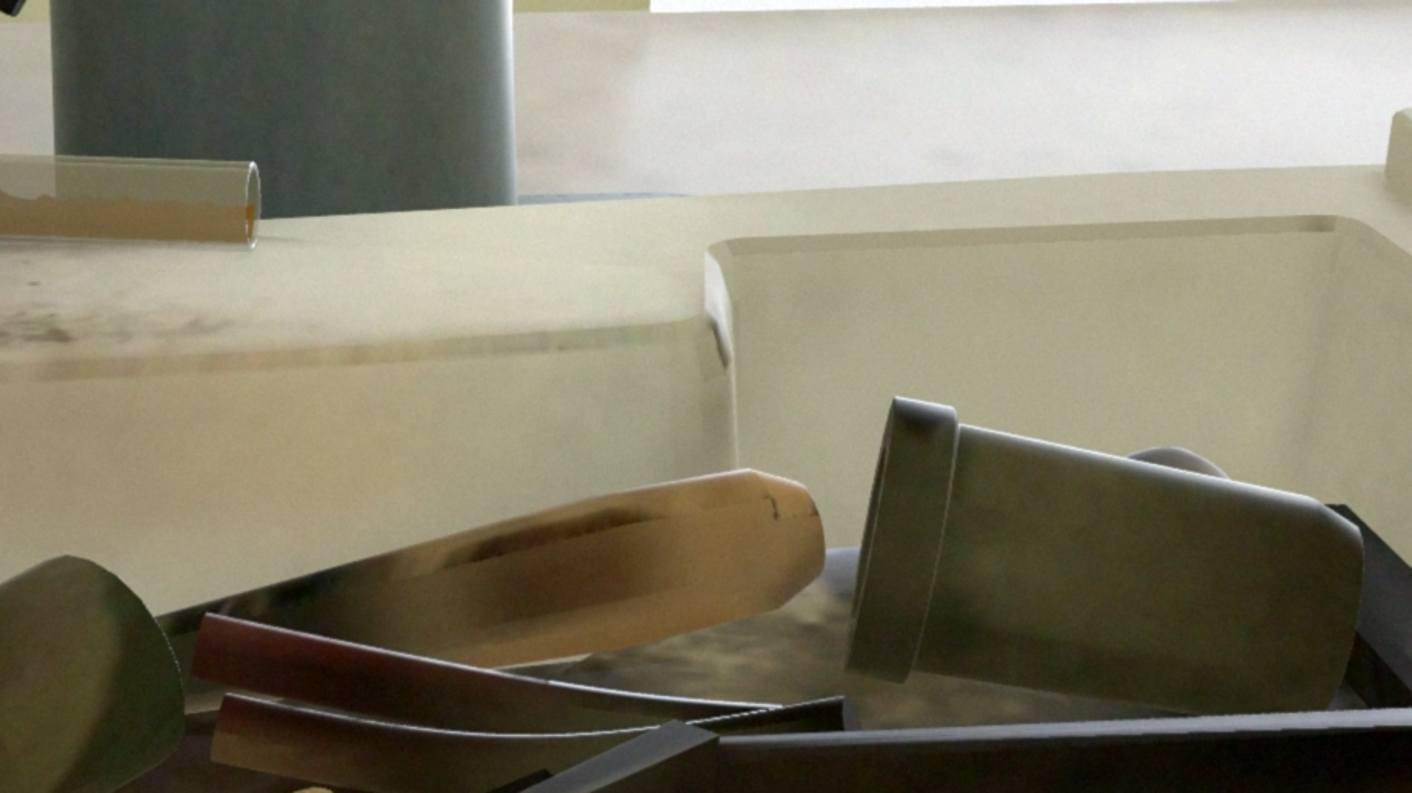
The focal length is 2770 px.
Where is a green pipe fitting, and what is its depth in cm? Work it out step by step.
Location: (1125, 627)
Endpoints: (862, 533), (1356, 623)
Size in pixels = √((1356 − 862)² + (623 − 533)²) = 502 px
True size ≈ 9.6 cm
Depth = focal length × true size / size in pixels = 2770 × 9.6 / 502 = 53.0 cm
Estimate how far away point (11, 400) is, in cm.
53.1
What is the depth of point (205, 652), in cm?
51.9
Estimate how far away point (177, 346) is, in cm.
54.3
